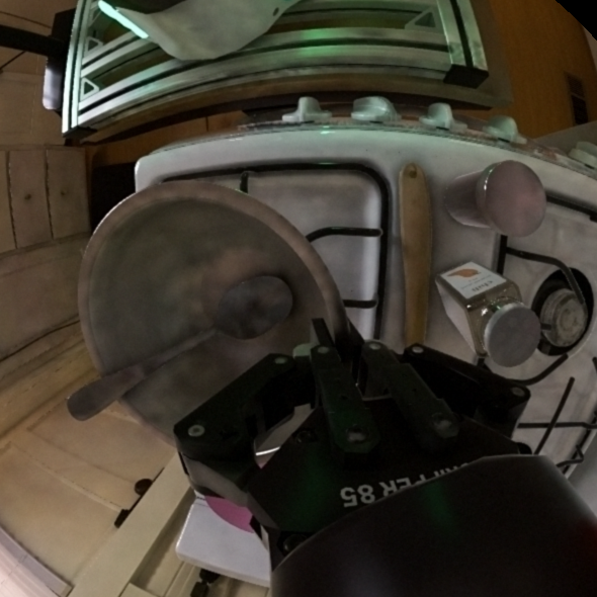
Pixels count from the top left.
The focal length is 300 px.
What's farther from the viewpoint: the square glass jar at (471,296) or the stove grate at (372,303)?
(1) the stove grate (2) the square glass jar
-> 1
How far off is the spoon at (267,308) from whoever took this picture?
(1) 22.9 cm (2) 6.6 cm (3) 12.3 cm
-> 1
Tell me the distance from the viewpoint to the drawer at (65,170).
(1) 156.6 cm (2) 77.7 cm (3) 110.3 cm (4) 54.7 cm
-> 3
